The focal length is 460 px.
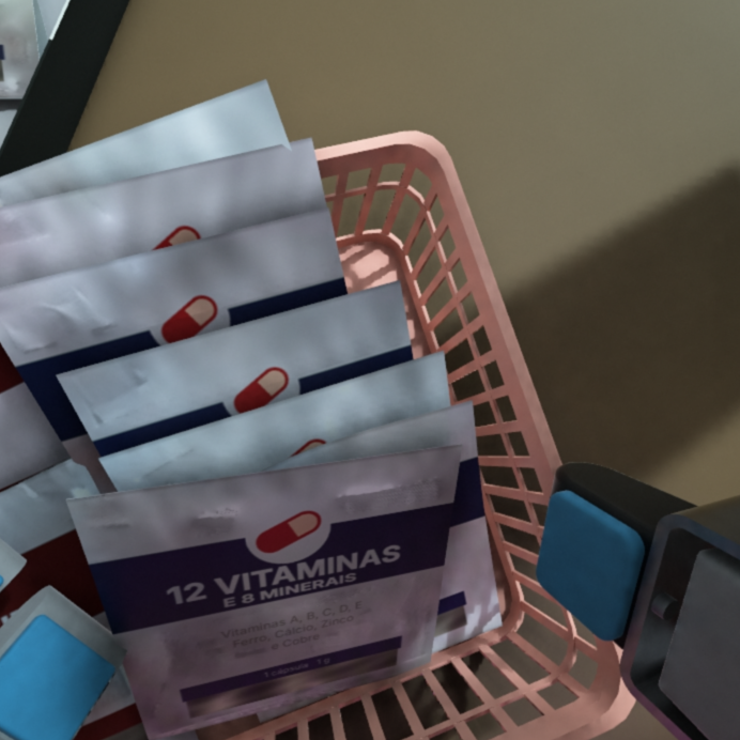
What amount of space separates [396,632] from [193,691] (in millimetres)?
59

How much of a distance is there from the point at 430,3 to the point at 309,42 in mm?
57

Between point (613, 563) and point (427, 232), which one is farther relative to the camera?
point (427, 232)

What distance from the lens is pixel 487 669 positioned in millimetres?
156

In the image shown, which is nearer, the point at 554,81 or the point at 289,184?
the point at 289,184

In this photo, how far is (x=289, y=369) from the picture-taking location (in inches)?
4.80

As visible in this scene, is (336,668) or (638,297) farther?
(638,297)

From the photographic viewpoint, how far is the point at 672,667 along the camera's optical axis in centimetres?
7.2

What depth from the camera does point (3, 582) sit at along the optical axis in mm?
96

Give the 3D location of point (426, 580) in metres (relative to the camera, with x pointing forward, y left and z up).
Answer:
(0.131, -0.016, -0.060)

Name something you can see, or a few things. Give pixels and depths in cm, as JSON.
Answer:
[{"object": "pink plastic basket", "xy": [610, 703], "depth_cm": 11.1}]

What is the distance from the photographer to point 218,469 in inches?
4.49

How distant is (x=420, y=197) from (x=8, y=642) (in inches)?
6.02

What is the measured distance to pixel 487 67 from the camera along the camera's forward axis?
0.20 meters

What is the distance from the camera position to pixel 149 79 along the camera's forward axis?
17.9 centimetres

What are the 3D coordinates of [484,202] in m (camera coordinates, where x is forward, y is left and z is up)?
(0.188, -0.046, 0.068)

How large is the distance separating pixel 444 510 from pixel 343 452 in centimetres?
3.2

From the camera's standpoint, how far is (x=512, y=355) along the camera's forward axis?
0.405ft
